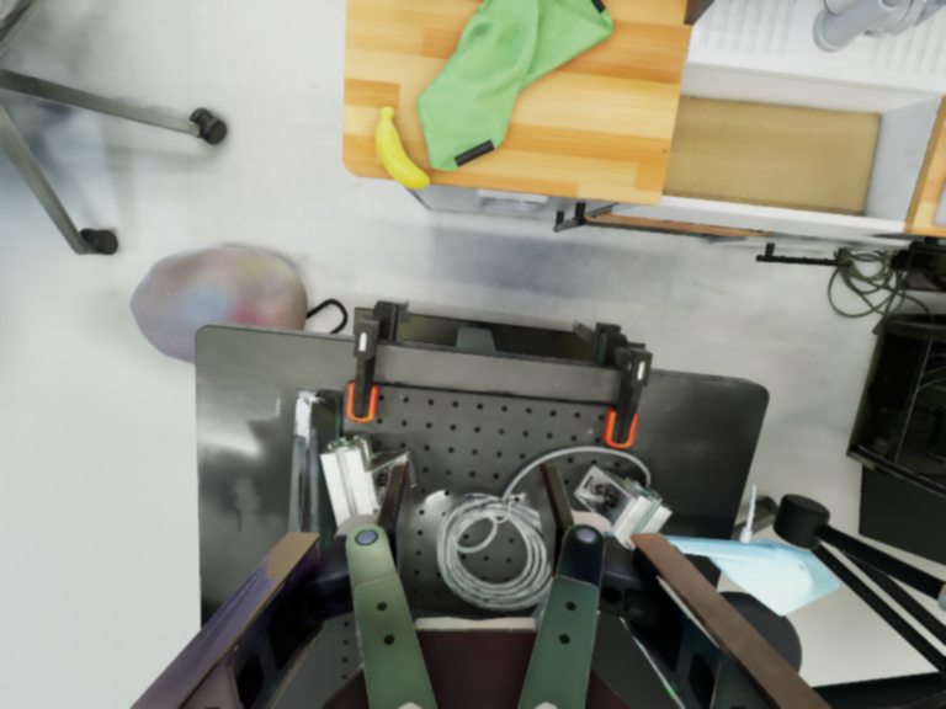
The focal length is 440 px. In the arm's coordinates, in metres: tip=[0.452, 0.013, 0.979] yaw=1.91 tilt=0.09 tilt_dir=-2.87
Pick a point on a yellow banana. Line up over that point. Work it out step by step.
Yellow banana: at (407, 169)
Going straight down, the gripper lands at: (470, 289)
Offset right in the image ≈ -0.074 m
Offset up in the image ≈ 0.186 m
Image right, in the arm's axes = (cos(yaw), sin(yaw)) = (cos(1.91), sin(1.91)) = (-0.333, 0.943)
Image up, in the arm's axes = (-sin(yaw), cos(yaw)) = (-0.943, -0.333)
Move = offset right * image right + offset up * image up = -0.074 * (-0.333, 0.943) + 0.186 * (-0.943, -0.333) = (-0.151, -0.132) m
Goal = tip + move = (0.452, 0.013) + (-0.151, -0.132) = (0.301, -0.119) m
Length of the move = sqrt((-0.151)^2 + (-0.132)^2) = 0.201 m
Lined up already (within 0.02 m)? 0.201 >= 0.02, so no
